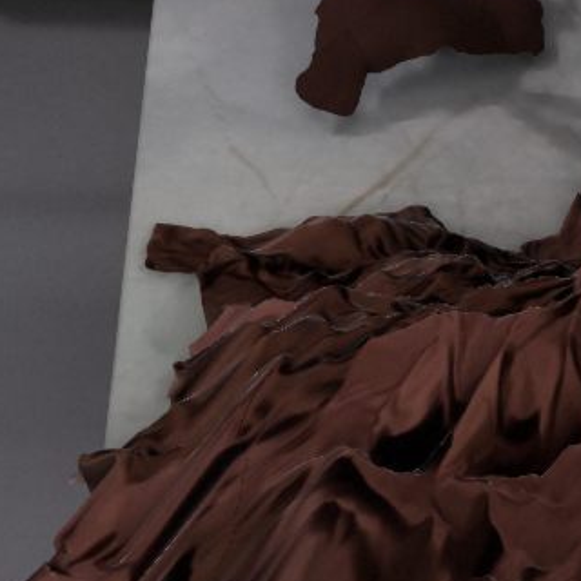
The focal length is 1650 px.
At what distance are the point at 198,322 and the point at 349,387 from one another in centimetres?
27.4

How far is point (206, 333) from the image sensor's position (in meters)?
1.305

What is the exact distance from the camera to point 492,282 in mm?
1203

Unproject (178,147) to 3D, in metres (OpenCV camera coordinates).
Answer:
(-0.100, -0.127, 1.467)

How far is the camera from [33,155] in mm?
2660

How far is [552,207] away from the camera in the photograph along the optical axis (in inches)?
55.25

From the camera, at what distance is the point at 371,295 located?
1188 millimetres

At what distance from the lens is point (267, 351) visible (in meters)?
1.189

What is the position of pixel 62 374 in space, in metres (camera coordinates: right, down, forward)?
(-0.335, 0.124, 2.412)

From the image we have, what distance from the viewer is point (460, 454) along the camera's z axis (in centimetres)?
105.8

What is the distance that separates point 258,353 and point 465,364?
0.563ft

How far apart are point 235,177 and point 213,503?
40.0cm

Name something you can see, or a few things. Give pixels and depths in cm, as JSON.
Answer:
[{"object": "brown cloth", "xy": [365, 39], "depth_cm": 144.5}, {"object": "heaped brown garment", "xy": [302, 434], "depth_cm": 111.2}]

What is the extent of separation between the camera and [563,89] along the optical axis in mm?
1479
